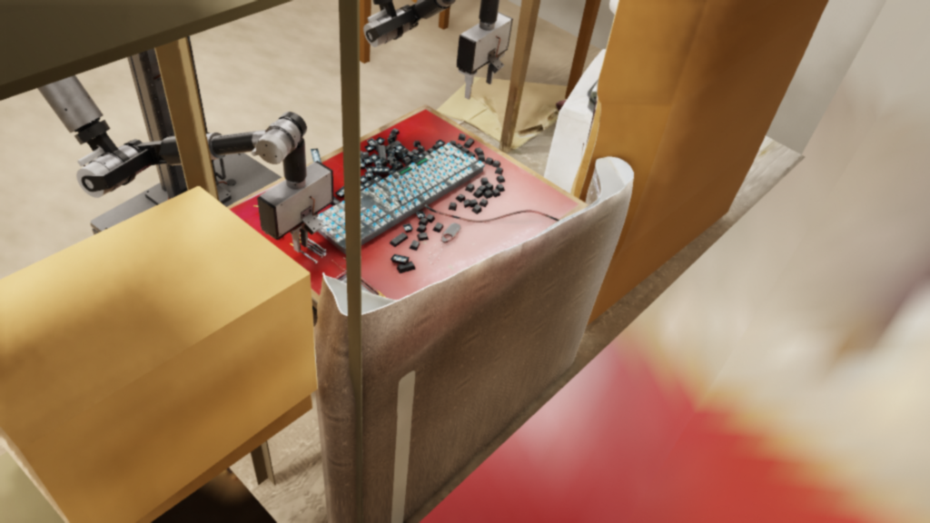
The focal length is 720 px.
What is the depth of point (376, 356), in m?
1.257
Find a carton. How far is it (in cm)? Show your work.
Pixel: (152, 371)
Edge pixels: (4, 447), (276, 247)
Size in the image = √((276 − 4)² + (447 − 247)²) = 338 px
True size ≈ 40.3 cm
Depth = focal length × true size / size in the image = 720 × 40.3 / 338 = 85.8 cm
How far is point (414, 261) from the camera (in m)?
1.509
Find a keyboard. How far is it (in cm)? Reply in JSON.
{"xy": [451, 162], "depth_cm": 170.9}
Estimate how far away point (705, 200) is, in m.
2.505
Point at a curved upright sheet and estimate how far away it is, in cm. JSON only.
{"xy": [425, 427], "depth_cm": 162.4}
